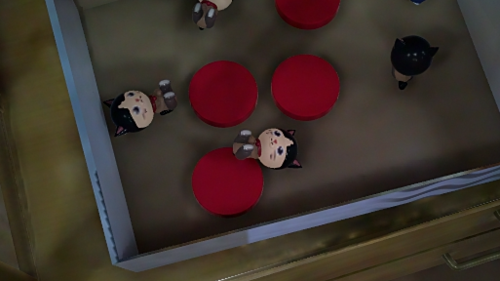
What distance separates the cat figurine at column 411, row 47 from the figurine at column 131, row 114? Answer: 17.6 centimetres.
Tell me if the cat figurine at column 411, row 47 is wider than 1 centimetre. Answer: Yep.
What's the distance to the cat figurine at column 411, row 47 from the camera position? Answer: 36.9 centimetres.
